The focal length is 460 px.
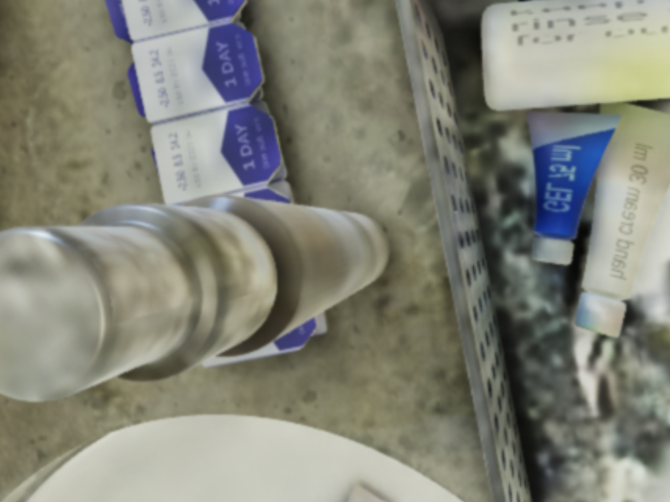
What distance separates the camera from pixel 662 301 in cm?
14.2

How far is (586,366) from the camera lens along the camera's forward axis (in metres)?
0.15

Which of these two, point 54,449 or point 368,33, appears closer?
point 368,33

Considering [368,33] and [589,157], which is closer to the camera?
[589,157]

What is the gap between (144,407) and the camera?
20.2 cm

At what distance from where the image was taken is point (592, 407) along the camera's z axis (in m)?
0.15

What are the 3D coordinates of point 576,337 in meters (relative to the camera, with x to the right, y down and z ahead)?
(0.088, 0.031, 0.151)

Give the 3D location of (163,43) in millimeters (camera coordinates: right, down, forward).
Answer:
(-55, -72, 177)

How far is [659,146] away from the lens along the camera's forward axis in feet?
0.44

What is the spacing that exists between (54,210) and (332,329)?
0.12 meters

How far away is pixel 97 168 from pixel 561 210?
17.4 cm

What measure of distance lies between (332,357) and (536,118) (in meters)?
0.12

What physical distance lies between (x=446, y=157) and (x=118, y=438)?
231mm

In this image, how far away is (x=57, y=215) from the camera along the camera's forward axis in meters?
0.21

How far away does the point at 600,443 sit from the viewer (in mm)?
150

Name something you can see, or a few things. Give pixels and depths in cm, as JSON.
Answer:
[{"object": "small blue tube", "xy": [581, 135], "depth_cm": 13.9}, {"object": "small white tube", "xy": [628, 193], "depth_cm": 13.3}, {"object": "white bottle", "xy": [559, 58], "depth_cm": 12.2}]

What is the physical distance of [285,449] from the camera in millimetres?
321
